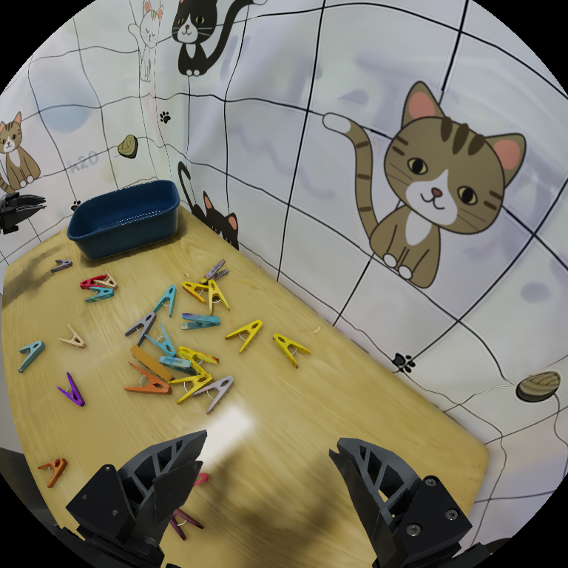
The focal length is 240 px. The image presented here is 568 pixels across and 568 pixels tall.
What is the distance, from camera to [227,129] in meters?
0.258

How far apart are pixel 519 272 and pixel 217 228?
1.548ft

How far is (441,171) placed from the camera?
0.143 metres

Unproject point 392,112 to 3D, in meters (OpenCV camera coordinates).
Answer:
(0.090, -0.142, 0.143)

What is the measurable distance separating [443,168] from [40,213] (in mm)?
729

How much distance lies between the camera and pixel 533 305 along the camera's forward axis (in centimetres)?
12.7

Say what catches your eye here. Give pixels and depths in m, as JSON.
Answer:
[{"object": "blue clothespin", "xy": [205, 319], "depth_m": 0.300}, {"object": "blue plastic storage box", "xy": [134, 226], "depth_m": 0.346}, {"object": "yellow clothespin", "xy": [282, 345], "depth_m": 0.303}, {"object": "orange clothespin", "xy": [151, 384], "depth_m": 0.232}]

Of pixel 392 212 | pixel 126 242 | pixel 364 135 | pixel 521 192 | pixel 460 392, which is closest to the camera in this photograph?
pixel 521 192

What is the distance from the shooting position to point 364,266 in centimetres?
25.2

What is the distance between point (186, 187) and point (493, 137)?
0.502 meters

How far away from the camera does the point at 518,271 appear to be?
0.428 feet

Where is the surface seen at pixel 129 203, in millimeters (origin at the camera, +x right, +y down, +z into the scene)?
(-349, -181, 428)

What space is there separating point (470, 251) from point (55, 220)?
0.769 metres

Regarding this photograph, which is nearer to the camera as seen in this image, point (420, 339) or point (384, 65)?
point (384, 65)

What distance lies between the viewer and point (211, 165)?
324 millimetres

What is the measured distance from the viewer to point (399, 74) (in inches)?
4.60

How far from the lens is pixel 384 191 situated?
0.191 meters

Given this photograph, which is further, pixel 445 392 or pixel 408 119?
pixel 445 392
